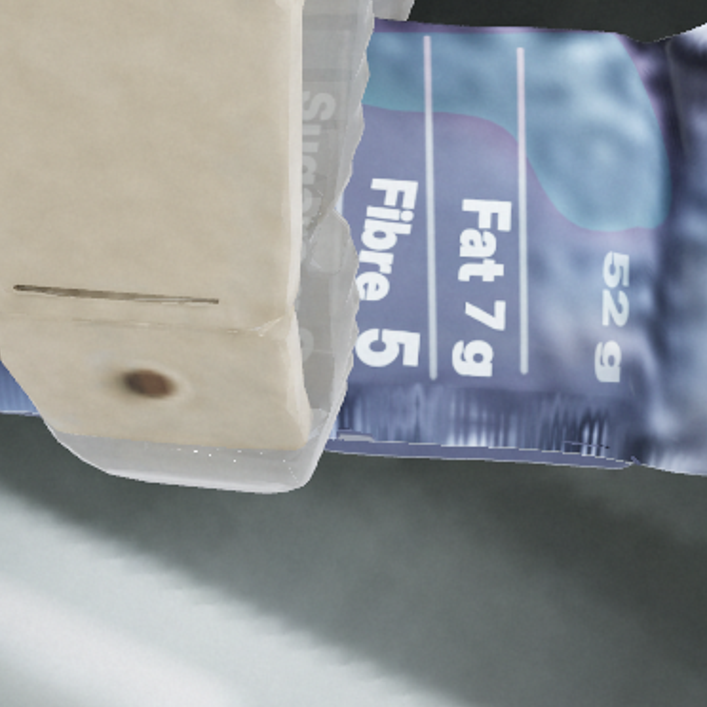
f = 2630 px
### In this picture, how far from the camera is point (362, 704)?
Approximately 17.5 inches

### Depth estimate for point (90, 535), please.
Approximately 18.3 inches

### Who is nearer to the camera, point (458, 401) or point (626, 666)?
Point (458, 401)

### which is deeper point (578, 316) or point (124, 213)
Point (578, 316)

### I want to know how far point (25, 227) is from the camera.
Approximately 9.7 inches

